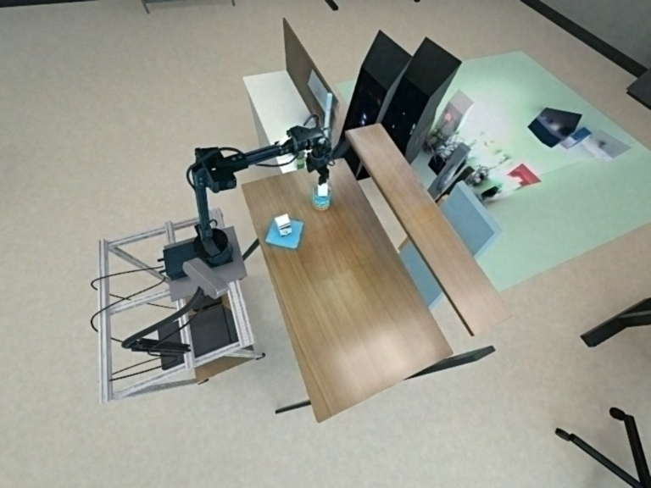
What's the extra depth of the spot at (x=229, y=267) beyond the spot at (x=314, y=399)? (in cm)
14.1

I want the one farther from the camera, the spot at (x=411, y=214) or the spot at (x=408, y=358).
spot at (x=411, y=214)

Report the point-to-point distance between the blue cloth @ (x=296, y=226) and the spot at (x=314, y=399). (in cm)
53.6

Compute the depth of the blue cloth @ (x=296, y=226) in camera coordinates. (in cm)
86.6

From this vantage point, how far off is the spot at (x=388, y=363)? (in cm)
69.6

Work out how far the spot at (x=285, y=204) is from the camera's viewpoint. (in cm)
91.4

